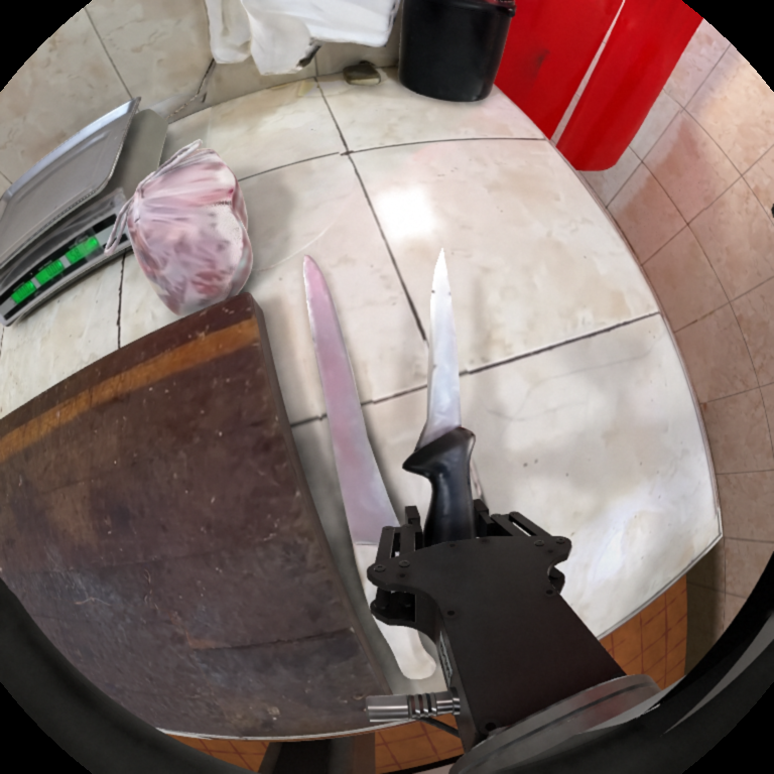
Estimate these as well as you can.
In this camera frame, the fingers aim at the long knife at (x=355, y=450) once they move up.
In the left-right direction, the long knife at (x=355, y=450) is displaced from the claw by 56 mm to the left.
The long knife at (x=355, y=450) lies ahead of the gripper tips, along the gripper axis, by 81 mm.
